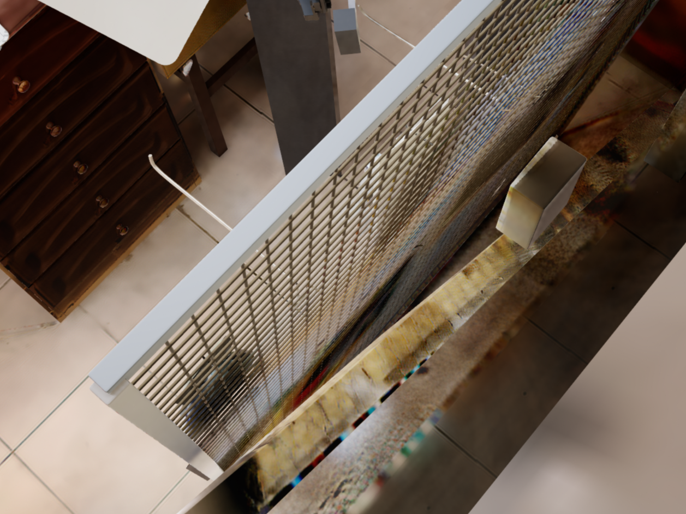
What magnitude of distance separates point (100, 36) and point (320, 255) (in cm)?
96.9

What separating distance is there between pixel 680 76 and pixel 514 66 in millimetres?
1440

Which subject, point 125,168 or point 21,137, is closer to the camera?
point 21,137

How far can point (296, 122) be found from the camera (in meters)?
1.981

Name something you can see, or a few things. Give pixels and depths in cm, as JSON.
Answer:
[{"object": "thin rod", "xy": [225, 225], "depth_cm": 92.9}, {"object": "grey wire rack", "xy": [346, 335], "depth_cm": 147.5}]

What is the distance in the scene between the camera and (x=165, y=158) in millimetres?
2010

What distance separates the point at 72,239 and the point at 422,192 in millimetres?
1109

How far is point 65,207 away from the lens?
1814 mm

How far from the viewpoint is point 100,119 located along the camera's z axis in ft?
5.655

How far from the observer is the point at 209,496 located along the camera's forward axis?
3.053 ft

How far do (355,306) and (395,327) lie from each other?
0.082 metres

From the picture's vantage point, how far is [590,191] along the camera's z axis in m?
1.719

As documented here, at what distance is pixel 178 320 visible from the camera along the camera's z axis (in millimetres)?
541

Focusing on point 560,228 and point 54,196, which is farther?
point 54,196

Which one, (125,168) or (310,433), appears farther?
(125,168)

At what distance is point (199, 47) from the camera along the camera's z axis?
180.2 cm

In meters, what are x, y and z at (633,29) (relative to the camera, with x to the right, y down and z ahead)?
(0.566, -0.444, 1.719)

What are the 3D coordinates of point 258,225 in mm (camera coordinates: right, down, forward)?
(-53, -20, 559)
